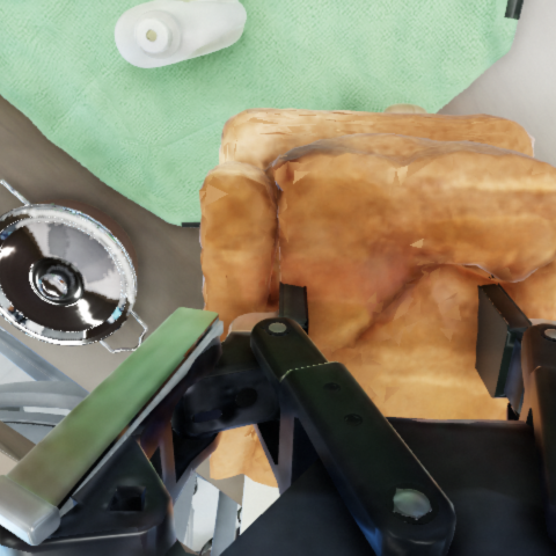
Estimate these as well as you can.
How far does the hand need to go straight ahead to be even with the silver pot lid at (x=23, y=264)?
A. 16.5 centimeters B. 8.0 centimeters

A

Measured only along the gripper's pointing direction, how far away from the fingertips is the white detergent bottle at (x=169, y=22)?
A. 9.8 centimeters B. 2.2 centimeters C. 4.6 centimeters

A

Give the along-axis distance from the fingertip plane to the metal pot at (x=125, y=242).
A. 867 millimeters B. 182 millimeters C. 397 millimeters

B

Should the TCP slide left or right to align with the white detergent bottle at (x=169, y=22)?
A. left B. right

A

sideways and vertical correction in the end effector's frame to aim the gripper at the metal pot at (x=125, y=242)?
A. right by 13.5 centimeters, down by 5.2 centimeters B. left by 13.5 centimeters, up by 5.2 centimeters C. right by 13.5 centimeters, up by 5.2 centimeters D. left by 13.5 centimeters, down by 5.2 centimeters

D

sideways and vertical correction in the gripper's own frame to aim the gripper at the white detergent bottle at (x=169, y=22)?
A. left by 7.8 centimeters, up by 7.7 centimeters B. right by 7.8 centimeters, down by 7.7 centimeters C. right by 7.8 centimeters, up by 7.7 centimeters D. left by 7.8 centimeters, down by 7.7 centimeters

A

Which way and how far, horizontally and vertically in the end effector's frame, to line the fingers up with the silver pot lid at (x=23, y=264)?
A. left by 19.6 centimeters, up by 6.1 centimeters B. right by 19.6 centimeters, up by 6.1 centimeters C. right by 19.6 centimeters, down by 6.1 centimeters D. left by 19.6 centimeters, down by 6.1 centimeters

D

